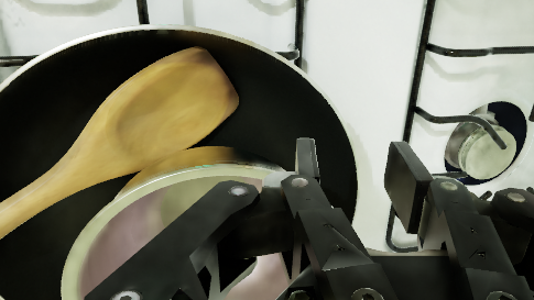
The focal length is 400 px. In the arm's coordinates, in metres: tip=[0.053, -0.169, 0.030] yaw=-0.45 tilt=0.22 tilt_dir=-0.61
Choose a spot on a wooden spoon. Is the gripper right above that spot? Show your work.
Wooden spoon: pixel (160, 110)
Spot straight below the gripper: (286, 80)
Gap right in the image ≈ -0.085 m
Gap up in the image ≈ -0.019 m
Image right, in the arm's axes = (cos(yaw), sin(yaw)) = (cos(-0.45), sin(-0.45)) = (0.900, -0.435)
Image up, in the arm's axes = (-sin(yaw), cos(yaw)) = (0.435, 0.900)
Move = gap right · image right + gap up · image up = -0.085 · (0.900, -0.435) + (-0.019) · (0.435, 0.900) = (-0.085, 0.020) m
Target = tip + move = (0.053, -0.169) + (-0.085, 0.020) = (-0.032, -0.149) m
Distance to move = √((-0.085)² + 0.020²) = 0.087 m
Lined up (within 0.02 m)? 0.087 ≥ 0.02, so no
